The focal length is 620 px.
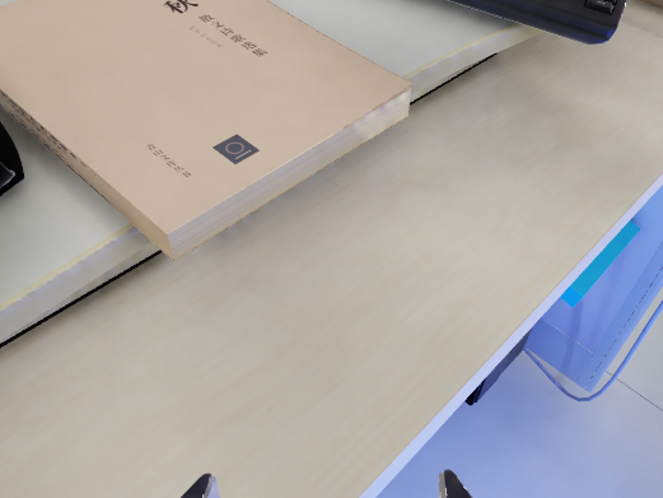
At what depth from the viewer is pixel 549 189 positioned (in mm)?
409

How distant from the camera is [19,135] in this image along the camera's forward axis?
33.6cm

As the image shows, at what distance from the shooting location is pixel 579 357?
1.109 m

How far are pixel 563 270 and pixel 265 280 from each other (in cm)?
17.4

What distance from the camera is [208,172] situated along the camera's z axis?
29.5 centimetres

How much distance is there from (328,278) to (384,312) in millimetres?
39

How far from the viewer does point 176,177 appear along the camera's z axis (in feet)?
0.959

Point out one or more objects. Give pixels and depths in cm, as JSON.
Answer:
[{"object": "book", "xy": [177, 56], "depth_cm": 35.8}]

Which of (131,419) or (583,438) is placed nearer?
(131,419)

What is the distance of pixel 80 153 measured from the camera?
11.85 inches

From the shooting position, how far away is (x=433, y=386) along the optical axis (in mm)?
307

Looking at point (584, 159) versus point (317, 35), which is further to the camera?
point (584, 159)

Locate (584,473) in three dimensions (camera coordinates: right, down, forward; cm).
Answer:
(43.6, 38.6, 104.4)

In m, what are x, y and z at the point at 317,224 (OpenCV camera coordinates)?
(-0.008, -0.015, 0.381)

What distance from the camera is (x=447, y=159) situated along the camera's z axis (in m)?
0.426

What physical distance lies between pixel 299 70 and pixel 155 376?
0.593 ft

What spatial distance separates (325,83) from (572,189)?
18.4 cm

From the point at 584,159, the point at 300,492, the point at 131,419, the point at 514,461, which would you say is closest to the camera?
the point at 300,492
